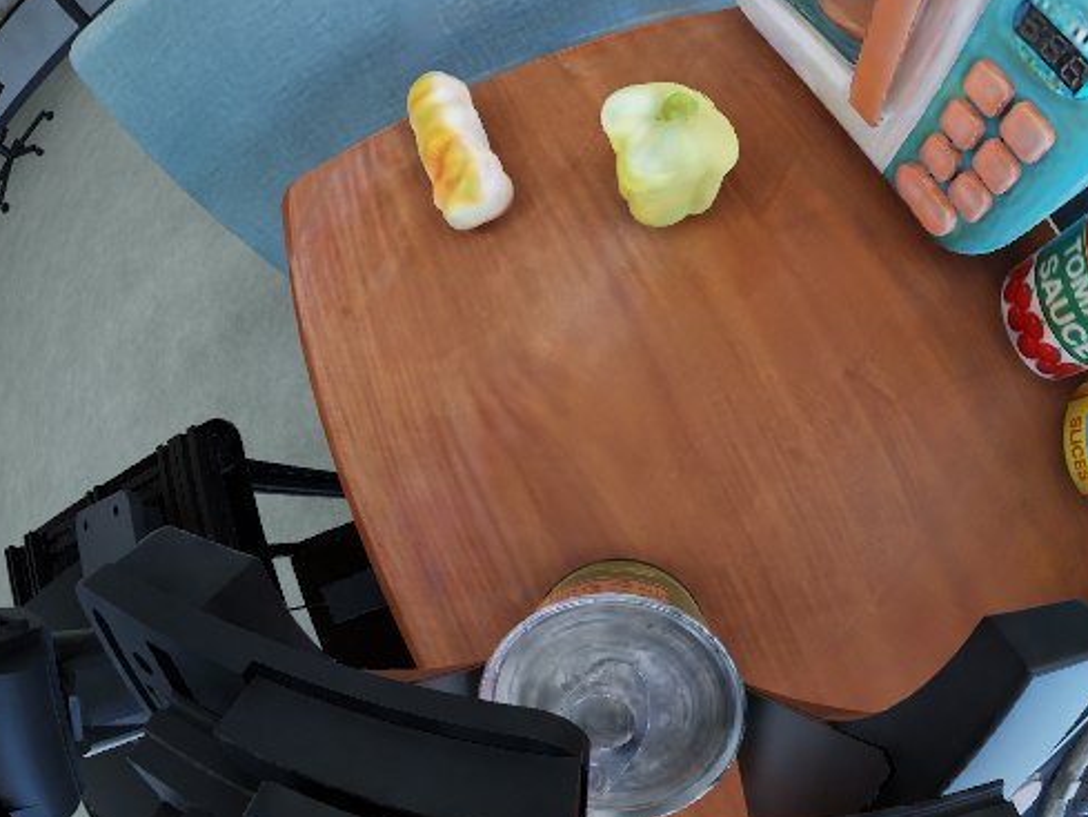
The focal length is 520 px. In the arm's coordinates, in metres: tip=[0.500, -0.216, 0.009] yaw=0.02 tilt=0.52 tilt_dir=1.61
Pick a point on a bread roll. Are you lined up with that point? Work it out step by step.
Bread roll: at (450, 123)
Spot straight below the gripper: (616, 646)
Offset right in the picture ≈ -0.094 m
Offset up in the picture ≈ 0.216 m
Picture right, in the arm's axes = (cos(yaw), sin(yaw)) = (cos(0.02), sin(0.02)) = (1.000, 0.020)
Picture up, in the arm's axes = (-sin(yaw), cos(yaw)) = (-0.020, 1.000)
Move = offset right × picture right + offset up × picture up = -0.094 × (1.000, 0.020) + 0.216 × (-0.020, 1.000) = (-0.098, 0.214) m
Goal = tip + move = (0.500, -0.216) + (-0.098, 0.214) = (0.402, -0.002) m
Distance to move = √((-0.098)² + 0.214²) = 0.235 m
Lined up (within 0.02 m)? 0.235 ≥ 0.02, so no
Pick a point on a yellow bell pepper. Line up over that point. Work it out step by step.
Yellow bell pepper: at (673, 145)
Spot straight below the gripper: (616, 646)
Offset right in the picture ≈ 0.008 m
Offset up in the picture ≈ 0.181 m
Picture right, in the arm's axes = (cos(yaw), sin(yaw)) = (cos(0.02), sin(0.02)) = (1.000, 0.020)
Picture up, in the arm's axes = (-sin(yaw), cos(yaw)) = (-0.020, 1.000)
Move = offset right × picture right + offset up × picture up = 0.008 × (1.000, 0.020) + 0.181 × (-0.020, 1.000) = (0.004, 0.181) m
Goal = tip + move = (0.500, -0.216) + (0.004, 0.181) = (0.504, -0.035) m
Distance to move = √(0.004² + 0.181²) = 0.181 m
Lined up already (within 0.02 m)? 0.181 ≥ 0.02, so no
